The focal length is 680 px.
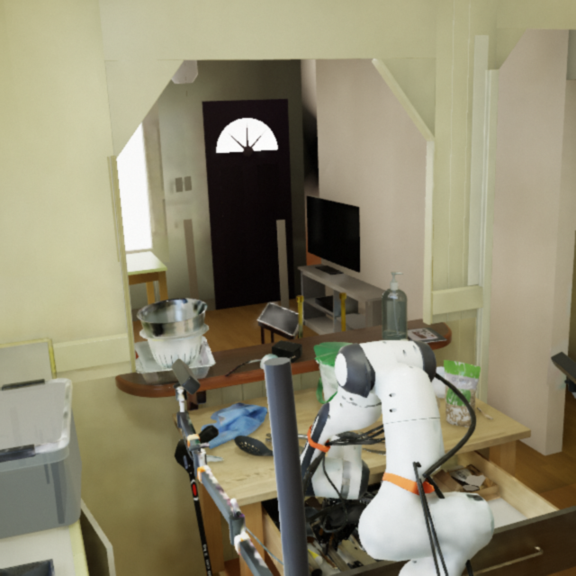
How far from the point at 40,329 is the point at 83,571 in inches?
36.08

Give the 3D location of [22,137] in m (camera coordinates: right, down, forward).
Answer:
(-0.835, -0.473, 2.146)

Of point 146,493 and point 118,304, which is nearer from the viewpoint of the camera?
point 118,304

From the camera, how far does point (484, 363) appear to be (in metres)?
2.99

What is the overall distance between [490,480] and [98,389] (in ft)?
4.48

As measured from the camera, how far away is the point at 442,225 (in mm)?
2781

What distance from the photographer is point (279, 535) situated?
188.5 centimetres

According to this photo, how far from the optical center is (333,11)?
242.3cm

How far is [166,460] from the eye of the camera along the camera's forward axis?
2561 millimetres

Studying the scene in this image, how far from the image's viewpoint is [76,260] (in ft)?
7.50

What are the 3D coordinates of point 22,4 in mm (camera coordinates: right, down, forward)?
(-804, -856, 2068)

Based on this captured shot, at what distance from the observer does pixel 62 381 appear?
2.09 metres

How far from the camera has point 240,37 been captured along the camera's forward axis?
91.51 inches

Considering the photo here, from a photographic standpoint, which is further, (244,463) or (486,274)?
(486,274)

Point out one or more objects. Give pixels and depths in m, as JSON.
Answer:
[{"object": "black case", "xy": [289, 348], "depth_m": 2.503}, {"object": "pump bottle", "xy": [393, 295], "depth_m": 2.618}, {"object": "steel bowl", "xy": [153, 319], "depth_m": 2.478}]

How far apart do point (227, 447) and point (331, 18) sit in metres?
1.53

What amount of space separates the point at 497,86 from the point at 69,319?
1.85 meters

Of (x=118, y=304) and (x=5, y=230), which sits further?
(x=118, y=304)
